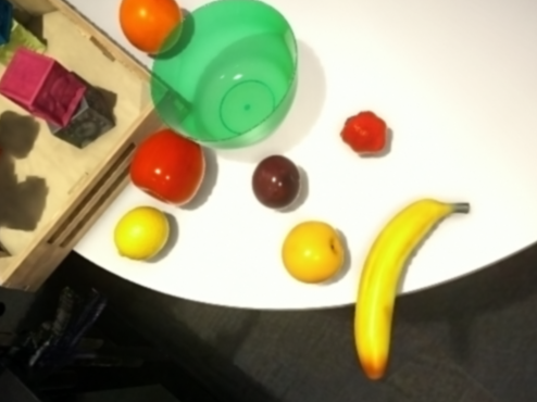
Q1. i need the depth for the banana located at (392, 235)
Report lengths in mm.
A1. roughly 448 millimetres

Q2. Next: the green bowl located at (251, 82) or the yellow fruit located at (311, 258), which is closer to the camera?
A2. the yellow fruit

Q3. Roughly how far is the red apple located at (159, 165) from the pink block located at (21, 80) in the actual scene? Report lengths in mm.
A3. roughly 175 millimetres

